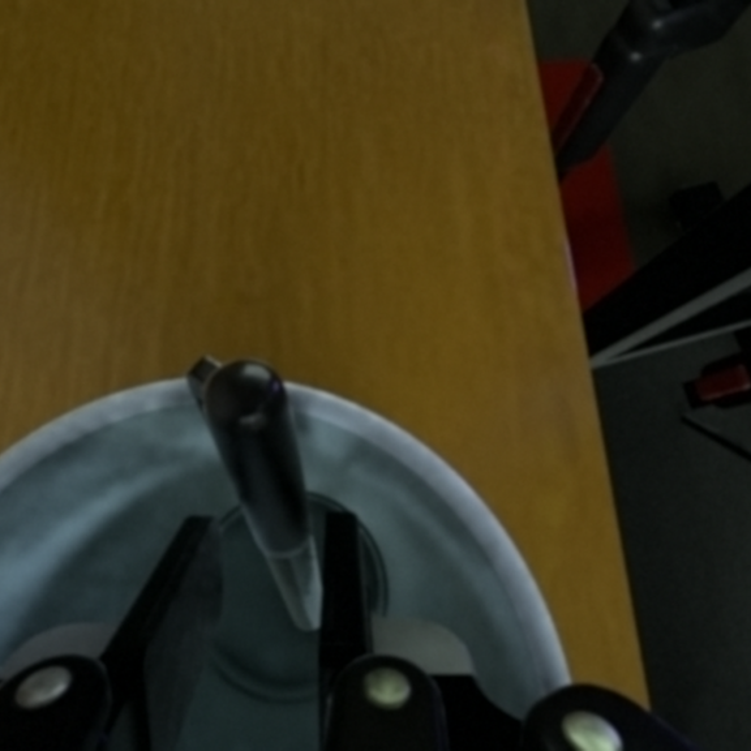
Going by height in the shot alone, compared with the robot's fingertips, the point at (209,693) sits lower.
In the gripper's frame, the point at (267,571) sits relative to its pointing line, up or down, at 5.0 cm down.
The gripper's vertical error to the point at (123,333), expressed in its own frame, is 3.0 cm up.
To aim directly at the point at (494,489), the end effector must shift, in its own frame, down.
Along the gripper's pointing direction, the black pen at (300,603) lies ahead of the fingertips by 2.8 cm.
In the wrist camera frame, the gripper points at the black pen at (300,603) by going down.
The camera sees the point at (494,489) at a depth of 18.9 cm.
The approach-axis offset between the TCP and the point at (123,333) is 11.7 cm.
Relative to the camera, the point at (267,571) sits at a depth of 17.7 cm.
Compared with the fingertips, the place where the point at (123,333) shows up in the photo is higher.
